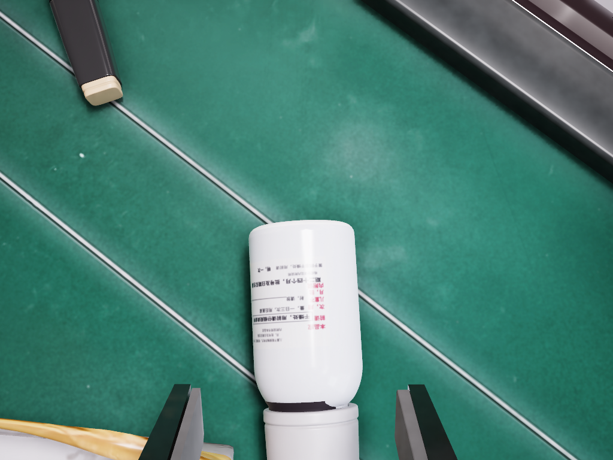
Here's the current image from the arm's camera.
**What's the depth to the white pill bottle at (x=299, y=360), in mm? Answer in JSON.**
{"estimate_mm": 213}

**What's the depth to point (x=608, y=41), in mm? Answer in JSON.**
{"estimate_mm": 267}

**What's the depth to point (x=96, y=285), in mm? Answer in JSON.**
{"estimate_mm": 252}

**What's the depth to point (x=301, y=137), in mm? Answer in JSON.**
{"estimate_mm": 259}

